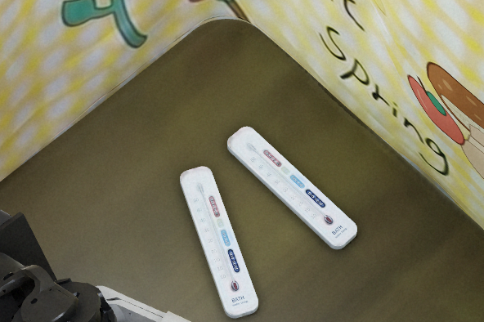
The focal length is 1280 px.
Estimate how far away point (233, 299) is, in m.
1.09
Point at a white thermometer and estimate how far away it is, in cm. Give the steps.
Pixel: (221, 242)
Edge pixels: (202, 247), (235, 236)
Apparent size = sqrt((235 - 202)^2 + (247 - 236)^2) = 35 px
True size ≈ 3.0 cm
Depth = focal length * true size / apparent size = 1280 * 3.0 / 35 = 109.7 cm
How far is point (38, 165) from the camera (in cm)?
116.4
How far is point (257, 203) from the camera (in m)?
1.14
